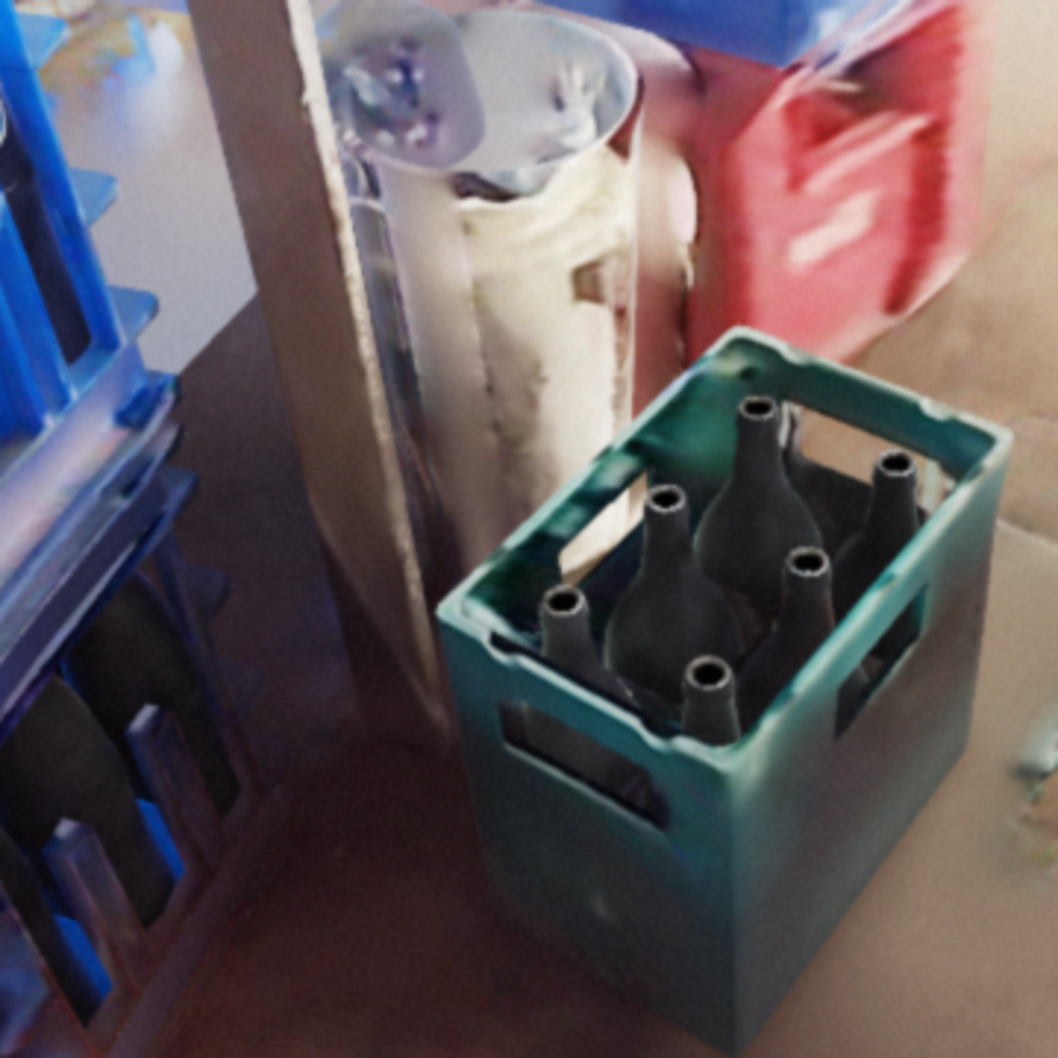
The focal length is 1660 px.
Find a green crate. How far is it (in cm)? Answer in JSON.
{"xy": [697, 927], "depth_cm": 96.5}
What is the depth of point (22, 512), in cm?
86.7
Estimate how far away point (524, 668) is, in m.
0.910
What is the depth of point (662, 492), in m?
1.014
